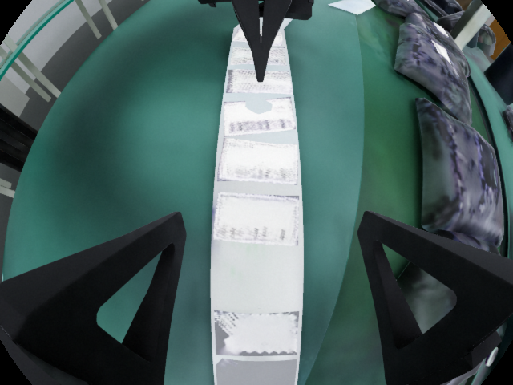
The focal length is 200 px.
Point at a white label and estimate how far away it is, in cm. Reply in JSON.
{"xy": [233, 225], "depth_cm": 13.2}
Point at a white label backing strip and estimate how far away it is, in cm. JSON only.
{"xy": [232, 276], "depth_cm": 12.6}
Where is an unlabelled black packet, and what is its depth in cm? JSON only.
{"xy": [472, 204], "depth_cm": 11.9}
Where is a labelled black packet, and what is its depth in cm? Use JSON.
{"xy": [422, 50], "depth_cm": 18.0}
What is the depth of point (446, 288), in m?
0.10
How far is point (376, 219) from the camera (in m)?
0.07
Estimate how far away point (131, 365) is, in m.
0.04
